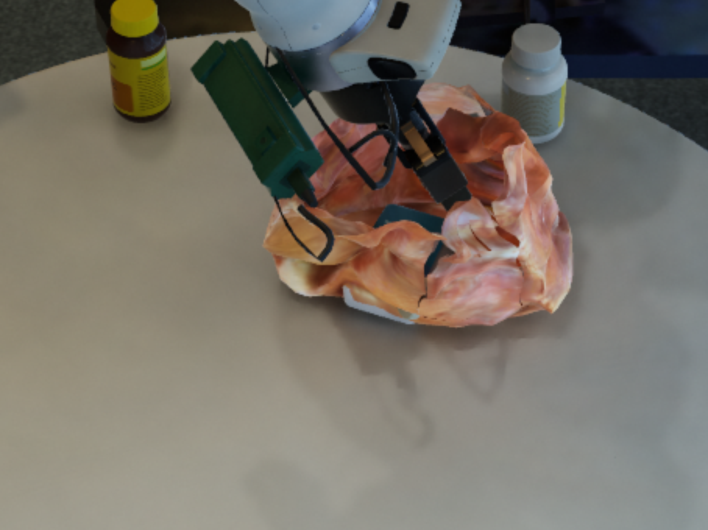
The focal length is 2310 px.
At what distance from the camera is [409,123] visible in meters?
1.59

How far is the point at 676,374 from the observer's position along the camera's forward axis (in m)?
1.75

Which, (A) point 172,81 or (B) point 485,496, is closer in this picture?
(B) point 485,496

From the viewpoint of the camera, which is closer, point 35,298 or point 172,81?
point 35,298

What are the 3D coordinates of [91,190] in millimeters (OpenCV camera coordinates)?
(-216, -61, 1902)

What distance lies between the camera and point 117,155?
1933mm

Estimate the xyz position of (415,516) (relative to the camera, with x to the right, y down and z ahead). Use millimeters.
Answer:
(44, 181, 1656)

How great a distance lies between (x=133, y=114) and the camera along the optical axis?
195.0cm

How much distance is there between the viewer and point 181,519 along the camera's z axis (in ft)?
5.43

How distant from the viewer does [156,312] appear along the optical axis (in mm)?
1803

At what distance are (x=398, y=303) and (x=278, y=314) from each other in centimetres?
11.4

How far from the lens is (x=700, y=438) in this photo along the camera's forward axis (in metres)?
1.71

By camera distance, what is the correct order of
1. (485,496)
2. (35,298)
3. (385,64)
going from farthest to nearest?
1. (35,298)
2. (485,496)
3. (385,64)

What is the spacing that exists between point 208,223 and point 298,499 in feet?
0.98

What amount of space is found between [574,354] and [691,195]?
208 millimetres

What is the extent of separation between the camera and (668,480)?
1677mm

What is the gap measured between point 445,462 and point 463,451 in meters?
0.02
